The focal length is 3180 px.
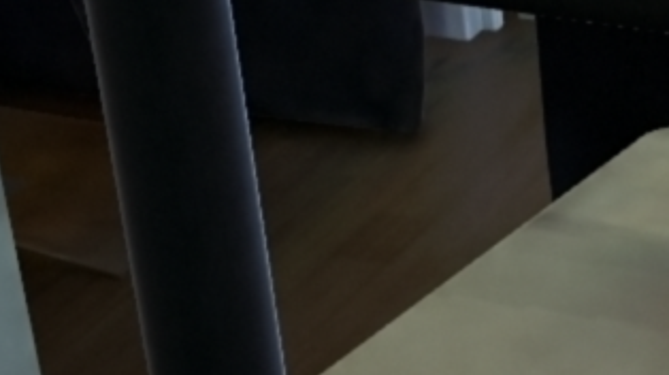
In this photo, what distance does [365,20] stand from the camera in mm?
2882

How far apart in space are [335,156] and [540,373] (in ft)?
6.473

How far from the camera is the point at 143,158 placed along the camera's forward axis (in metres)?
0.716

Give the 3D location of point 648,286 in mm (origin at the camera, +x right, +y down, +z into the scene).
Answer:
(98, 31, 991)

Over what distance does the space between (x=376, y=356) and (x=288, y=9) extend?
76.89 inches

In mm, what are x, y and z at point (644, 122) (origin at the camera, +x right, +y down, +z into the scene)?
(137, -29, 1403)

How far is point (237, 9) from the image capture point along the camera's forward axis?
294.4 cm

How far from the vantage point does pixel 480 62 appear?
10.046 feet

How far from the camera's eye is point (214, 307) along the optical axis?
0.732 metres

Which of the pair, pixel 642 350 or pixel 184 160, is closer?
pixel 184 160

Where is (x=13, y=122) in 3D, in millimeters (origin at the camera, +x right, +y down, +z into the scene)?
(-306, -62, 3048)

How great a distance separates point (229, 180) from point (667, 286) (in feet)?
0.979

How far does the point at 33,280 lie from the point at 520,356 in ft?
6.054

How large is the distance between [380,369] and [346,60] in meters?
1.945

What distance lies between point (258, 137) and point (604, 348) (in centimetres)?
202.4

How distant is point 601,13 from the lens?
53.38 inches

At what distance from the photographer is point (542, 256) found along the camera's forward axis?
1018 mm

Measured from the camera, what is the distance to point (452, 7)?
3.095 metres

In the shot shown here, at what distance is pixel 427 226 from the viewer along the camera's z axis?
277.9 cm
